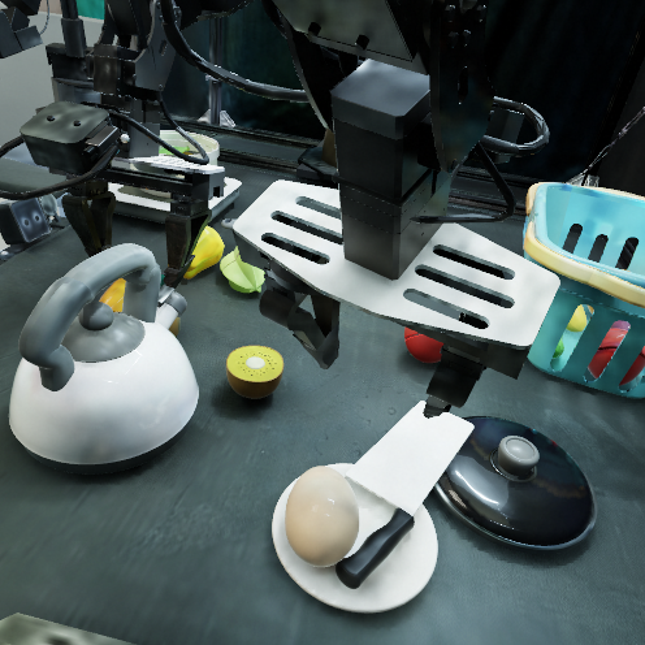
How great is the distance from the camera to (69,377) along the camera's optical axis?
320 millimetres

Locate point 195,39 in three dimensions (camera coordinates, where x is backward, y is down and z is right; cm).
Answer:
(-103.3, -56.0, -25.1)

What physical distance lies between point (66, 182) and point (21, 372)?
0.421 feet

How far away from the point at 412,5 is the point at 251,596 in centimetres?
28.4

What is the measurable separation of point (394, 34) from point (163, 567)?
11.28 inches

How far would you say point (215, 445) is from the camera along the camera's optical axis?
0.372 metres

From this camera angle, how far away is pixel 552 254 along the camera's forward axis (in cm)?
41.0

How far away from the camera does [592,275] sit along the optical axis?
395 millimetres

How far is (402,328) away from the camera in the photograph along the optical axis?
21.02 inches

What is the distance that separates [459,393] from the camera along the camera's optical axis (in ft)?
0.777

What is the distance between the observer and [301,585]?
0.921ft

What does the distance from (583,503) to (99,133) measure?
0.413 m

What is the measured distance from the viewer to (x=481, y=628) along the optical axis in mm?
284

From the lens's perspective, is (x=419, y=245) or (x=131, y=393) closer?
(x=419, y=245)

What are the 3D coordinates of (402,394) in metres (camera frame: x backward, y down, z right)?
(-0.445, 0.062, 0.069)

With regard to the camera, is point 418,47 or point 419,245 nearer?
point 418,47

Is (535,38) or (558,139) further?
(558,139)
